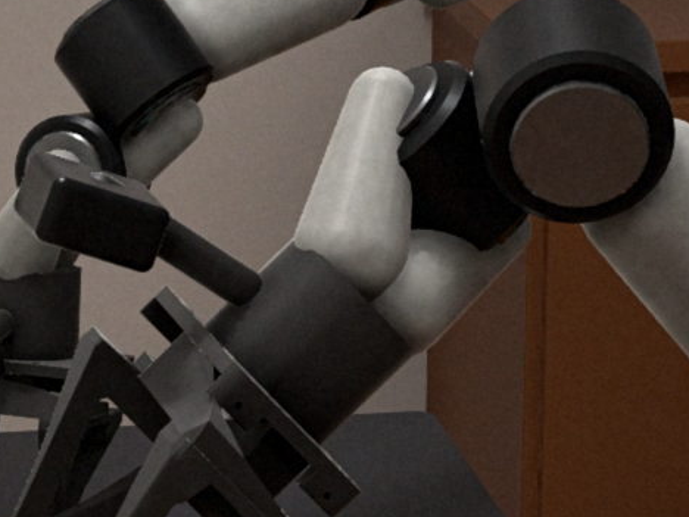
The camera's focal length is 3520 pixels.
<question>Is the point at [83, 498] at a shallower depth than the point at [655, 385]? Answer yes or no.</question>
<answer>yes</answer>
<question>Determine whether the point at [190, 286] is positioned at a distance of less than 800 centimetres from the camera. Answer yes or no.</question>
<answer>yes</answer>
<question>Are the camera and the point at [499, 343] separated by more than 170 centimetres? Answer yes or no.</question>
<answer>yes</answer>
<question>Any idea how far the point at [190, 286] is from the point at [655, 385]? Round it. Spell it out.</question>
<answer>fifty-nine centimetres</answer>
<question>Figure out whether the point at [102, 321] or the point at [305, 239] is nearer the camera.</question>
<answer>the point at [305, 239]</answer>
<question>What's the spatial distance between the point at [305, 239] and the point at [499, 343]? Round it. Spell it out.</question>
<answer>two hundred twenty centimetres</answer>
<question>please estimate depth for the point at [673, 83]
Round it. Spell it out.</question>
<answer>three hundred twenty-three centimetres</answer>
